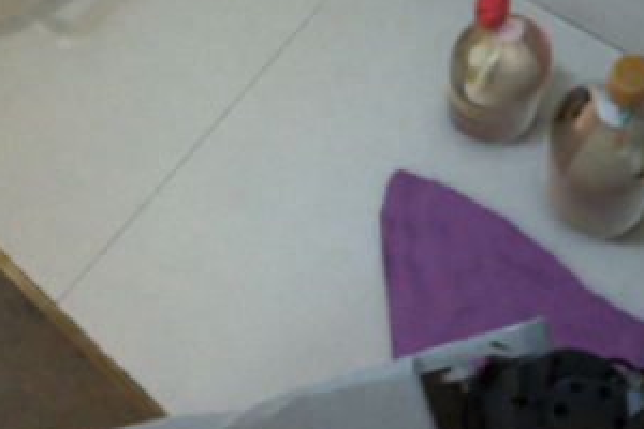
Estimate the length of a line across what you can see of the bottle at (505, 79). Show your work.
True span: about 8.8 cm
Edges: (448, 58), (540, 93)
Apparent span = sqrt((540 - 448)^2 + (93 - 58)^2) = 98 px
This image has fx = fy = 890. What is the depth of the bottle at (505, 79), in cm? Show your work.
Distance = focal length * true span / apparent span = 890 * 8.8 / 98 = 79.9 cm
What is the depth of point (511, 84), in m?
0.789
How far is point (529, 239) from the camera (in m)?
0.877
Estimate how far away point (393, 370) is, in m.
0.425
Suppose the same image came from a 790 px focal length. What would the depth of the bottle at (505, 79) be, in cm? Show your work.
Distance = focal length * true span / apparent span = 790 * 8.8 / 98 = 70.9 cm
